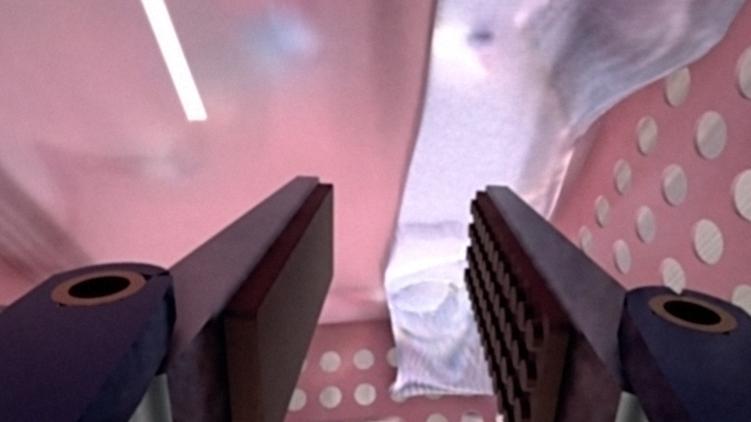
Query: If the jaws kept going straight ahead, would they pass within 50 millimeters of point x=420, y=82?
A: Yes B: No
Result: A
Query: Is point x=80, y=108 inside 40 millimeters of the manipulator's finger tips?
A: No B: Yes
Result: A
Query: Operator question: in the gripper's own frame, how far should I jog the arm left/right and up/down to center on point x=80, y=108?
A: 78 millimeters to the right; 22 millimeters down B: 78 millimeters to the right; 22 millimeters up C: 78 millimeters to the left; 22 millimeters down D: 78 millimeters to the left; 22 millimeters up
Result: D
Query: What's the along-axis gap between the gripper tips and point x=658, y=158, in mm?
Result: 19 millimeters
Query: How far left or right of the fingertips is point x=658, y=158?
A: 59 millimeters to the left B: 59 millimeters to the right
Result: B
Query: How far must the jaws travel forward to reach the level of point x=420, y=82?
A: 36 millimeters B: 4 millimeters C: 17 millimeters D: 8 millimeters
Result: A
